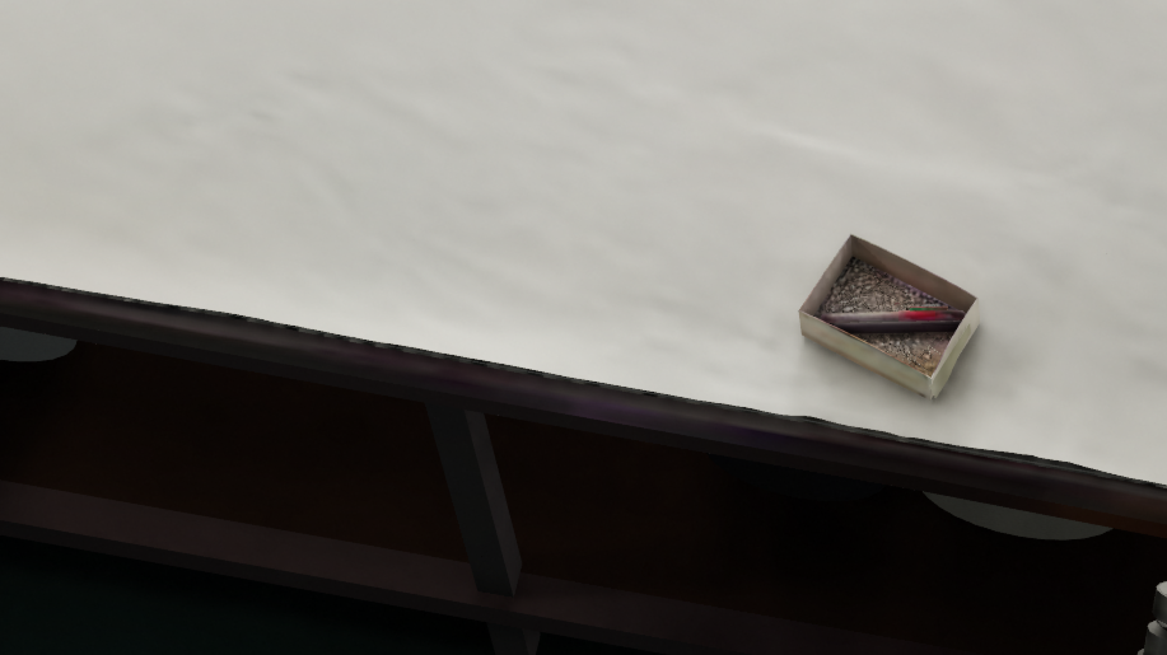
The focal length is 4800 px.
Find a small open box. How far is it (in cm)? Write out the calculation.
Pixel: (902, 266)
Edge pixels: (819, 279), (961, 352)
Apparent span = sqrt((961 - 819)^2 + (352 - 279)^2) = 160 px
Physical span: about 15.0 cm
Distance from the camera = focal length * physical span / apparent span = 4800 * 15.0 / 160 = 450.0 cm
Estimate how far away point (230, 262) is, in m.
4.577
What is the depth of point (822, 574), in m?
5.107
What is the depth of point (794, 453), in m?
4.458
